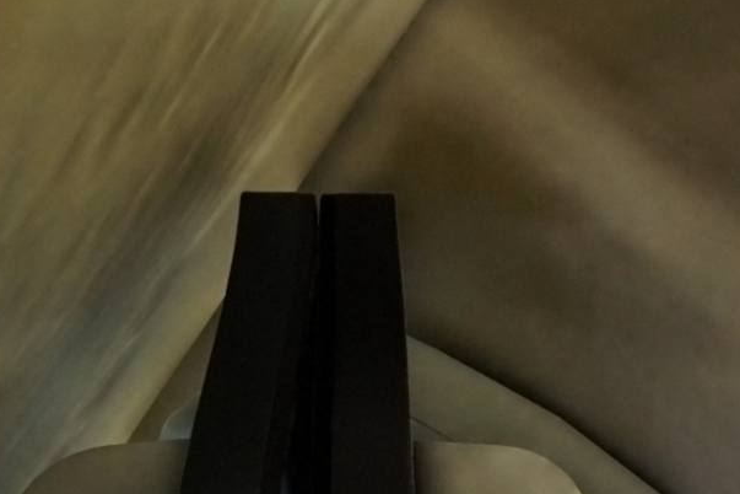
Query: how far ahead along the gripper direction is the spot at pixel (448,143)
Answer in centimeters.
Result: 2.0 centimeters
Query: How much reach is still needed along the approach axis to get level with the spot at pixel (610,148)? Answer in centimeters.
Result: 1.4 centimeters
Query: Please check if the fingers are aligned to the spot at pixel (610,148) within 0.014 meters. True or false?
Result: false
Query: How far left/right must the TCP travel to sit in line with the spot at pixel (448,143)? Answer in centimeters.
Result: 1.3 centimeters to the right
